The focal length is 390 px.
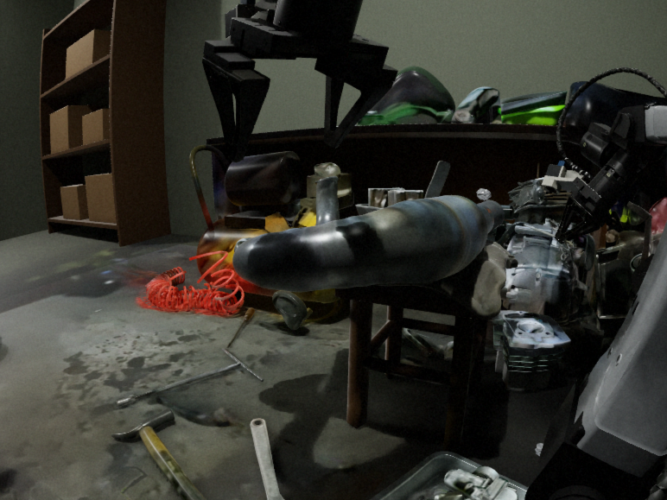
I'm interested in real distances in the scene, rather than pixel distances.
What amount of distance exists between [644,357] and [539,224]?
0.772 metres

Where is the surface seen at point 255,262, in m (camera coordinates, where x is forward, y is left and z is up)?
(0.373, 0.075, -0.012)

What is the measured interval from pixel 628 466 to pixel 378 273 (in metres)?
0.266

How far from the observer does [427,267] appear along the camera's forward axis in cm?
37.8

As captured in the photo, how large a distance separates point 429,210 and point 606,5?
143.9 centimetres

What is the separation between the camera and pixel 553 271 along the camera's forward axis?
0.762 metres

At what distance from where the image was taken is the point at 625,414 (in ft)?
0.443

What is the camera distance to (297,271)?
1.171ft

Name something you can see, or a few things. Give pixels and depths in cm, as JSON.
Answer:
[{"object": "red air hose coil", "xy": [163, 294], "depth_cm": 114.8}, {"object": "wooden stool", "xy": [462, 332], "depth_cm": 50.1}]

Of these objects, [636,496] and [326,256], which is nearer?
[636,496]

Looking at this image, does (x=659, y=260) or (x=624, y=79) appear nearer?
(x=659, y=260)

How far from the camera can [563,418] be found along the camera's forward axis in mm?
183

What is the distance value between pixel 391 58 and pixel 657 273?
5.247 ft

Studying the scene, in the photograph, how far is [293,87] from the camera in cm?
175.8

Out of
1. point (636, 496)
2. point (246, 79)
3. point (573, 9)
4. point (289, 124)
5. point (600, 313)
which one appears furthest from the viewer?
point (289, 124)

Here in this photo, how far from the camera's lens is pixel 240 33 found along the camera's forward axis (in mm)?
229

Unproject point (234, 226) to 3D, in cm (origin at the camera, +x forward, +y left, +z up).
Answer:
(112.8, 28.9, 6.8)

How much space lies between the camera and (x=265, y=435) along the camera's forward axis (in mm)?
593
